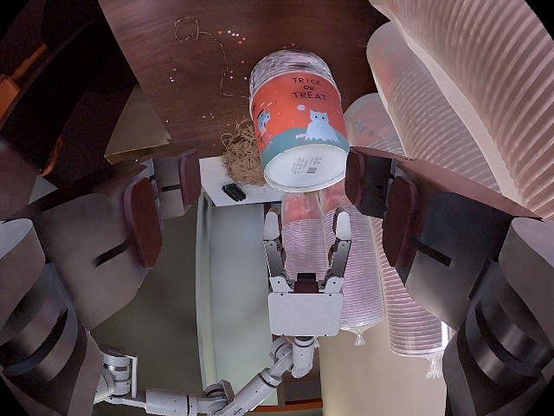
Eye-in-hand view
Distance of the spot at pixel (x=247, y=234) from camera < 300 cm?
Yes
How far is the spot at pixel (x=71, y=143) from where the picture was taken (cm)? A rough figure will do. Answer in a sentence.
The z-distance from the camera to the spot at pixel (x=71, y=143) is 112 cm.
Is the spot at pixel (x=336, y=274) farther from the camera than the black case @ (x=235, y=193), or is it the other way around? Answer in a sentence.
Of the spot at pixel (x=336, y=274) and the black case @ (x=235, y=193), the one farther from the camera is the black case @ (x=235, y=193).
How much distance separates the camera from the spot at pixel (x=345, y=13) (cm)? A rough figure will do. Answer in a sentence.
The camera sees the spot at pixel (x=345, y=13) at a depth of 25 cm.
